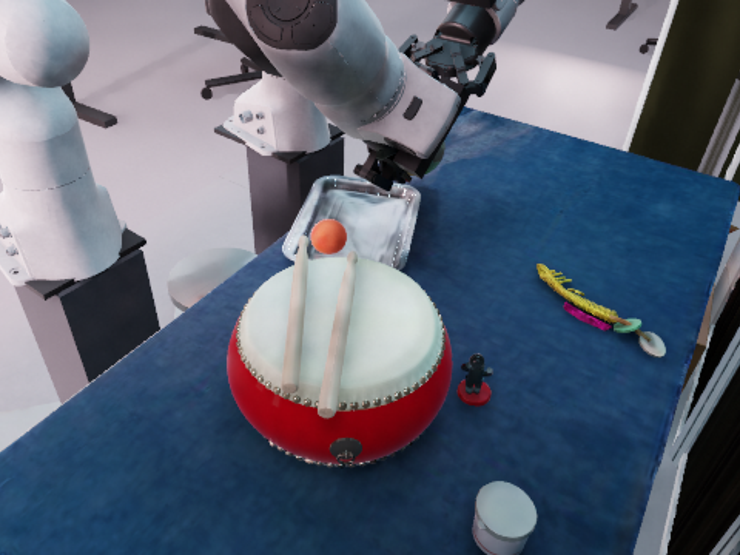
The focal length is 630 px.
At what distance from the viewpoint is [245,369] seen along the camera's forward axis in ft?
2.06

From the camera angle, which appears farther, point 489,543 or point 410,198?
point 410,198

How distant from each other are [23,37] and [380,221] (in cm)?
56.2

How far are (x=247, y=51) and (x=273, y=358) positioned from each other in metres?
0.28

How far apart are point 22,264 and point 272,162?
1.639 ft

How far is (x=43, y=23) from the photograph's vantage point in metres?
0.64

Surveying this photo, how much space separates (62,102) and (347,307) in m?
0.47

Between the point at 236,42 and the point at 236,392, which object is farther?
the point at 236,392

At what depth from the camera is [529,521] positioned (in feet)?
1.89

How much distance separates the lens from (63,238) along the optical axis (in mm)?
847

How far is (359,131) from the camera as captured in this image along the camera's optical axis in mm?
570

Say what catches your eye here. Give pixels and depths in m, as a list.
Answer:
- dark figurine [470,386]: 0.738 m
- wooden drumstick [296,341]: 0.611 m
- orange ball [327,241]: 0.919 m

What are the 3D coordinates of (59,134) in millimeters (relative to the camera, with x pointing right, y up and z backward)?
(-387, 177, -777)

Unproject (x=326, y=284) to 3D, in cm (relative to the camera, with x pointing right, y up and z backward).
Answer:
(-5.0, -0.8, -70.5)

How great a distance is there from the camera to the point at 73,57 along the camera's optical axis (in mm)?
677

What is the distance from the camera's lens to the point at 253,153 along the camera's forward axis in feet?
4.08

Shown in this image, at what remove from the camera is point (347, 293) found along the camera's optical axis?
0.67 metres

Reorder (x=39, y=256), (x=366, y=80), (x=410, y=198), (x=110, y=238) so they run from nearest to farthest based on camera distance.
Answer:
(x=366, y=80), (x=39, y=256), (x=110, y=238), (x=410, y=198)
